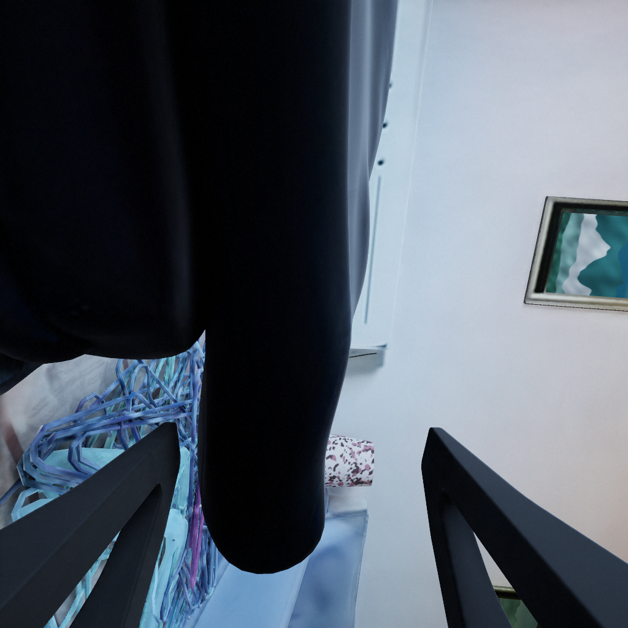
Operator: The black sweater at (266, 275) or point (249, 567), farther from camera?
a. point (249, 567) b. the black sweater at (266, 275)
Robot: a. point (249, 567)
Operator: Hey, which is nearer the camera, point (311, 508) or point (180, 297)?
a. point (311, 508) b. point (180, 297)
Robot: b. point (180, 297)
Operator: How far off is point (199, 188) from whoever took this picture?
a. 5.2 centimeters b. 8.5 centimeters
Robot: b. 8.5 centimeters
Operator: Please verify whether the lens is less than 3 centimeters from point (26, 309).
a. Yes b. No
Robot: b. No
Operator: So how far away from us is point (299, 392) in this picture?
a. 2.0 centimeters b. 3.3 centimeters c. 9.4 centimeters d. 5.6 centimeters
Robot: c. 9.4 centimeters
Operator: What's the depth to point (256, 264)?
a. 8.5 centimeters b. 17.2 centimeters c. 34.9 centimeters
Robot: a. 8.5 centimeters
